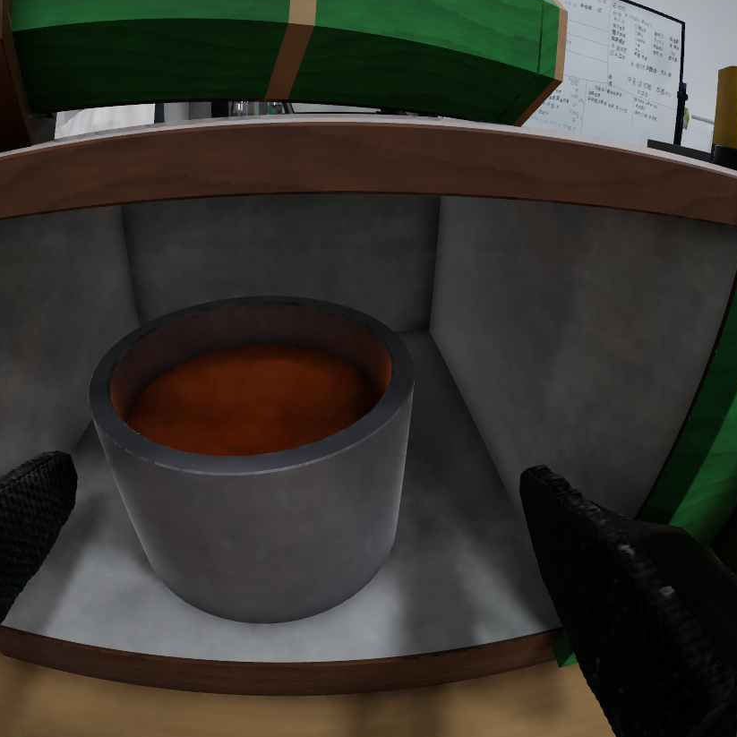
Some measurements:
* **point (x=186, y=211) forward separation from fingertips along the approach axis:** 3.8 inches.
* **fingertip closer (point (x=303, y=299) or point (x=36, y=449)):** Point (x=303, y=299).
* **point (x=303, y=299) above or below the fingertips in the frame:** Above.
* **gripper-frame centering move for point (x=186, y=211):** 2.1 inches to the left; 2.3 inches up.
